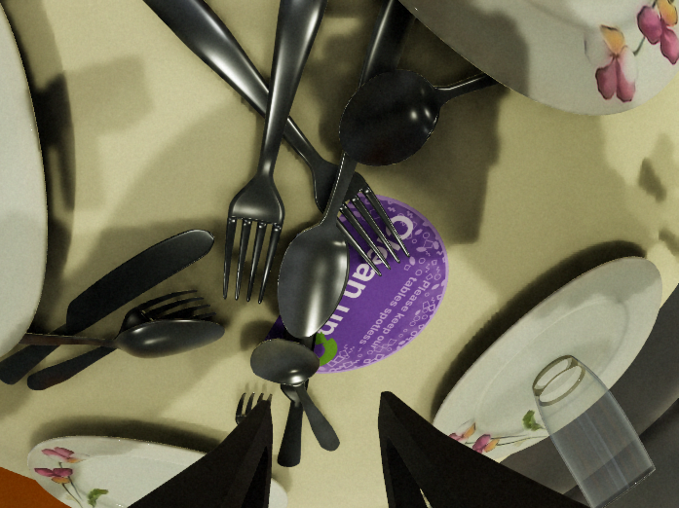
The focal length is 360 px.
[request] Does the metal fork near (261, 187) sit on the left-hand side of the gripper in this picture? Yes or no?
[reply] Yes.
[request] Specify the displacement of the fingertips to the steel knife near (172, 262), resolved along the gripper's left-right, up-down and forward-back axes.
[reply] 2.8 inches left, 0.9 inches up and 3.0 inches forward.
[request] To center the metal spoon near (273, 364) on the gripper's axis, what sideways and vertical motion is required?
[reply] 1.0 inches left and 1.9 inches down.
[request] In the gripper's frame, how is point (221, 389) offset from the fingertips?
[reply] 2.5 inches left, 3.1 inches down and 4.1 inches forward.
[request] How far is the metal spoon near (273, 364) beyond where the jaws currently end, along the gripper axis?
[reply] 3.7 inches.
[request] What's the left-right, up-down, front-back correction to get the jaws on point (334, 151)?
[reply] 0.2 inches right, 2.9 inches up and 3.1 inches forward.
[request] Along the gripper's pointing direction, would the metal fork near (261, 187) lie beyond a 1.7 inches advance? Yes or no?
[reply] Yes.
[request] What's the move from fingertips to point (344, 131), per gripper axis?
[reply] 0.3 inches right, 3.3 inches up and 2.4 inches forward.
